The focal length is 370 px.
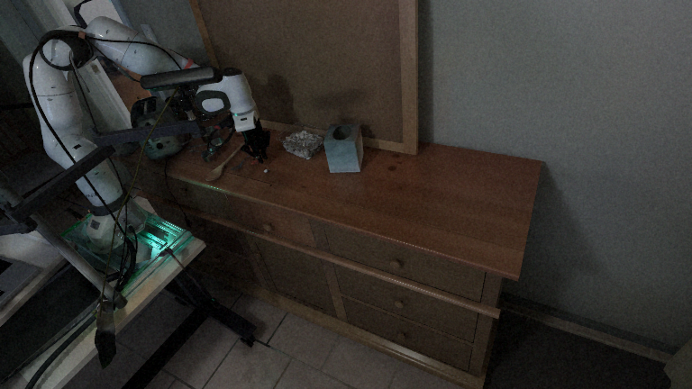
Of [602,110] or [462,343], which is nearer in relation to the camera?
[602,110]

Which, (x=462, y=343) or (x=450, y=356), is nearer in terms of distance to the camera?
(x=462, y=343)

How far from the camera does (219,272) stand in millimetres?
2108

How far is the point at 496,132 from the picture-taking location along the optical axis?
4.157 ft

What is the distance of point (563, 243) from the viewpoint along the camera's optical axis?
1442 mm

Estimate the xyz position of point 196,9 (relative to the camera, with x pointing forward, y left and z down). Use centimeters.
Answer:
(143.3, 57.1, -71.0)

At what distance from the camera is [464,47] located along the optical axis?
1.131 m

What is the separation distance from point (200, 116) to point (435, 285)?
1.330 m

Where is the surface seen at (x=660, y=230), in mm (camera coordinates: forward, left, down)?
(1222, -1026, 116)

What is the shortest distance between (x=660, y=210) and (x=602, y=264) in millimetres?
325

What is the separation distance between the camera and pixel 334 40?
1224 millimetres

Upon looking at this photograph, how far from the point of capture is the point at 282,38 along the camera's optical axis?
1320mm

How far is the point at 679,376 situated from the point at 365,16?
1.724 metres

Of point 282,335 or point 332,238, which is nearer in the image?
point 332,238

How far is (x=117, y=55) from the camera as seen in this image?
106.8 cm

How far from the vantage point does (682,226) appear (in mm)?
1178

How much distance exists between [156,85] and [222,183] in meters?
0.648
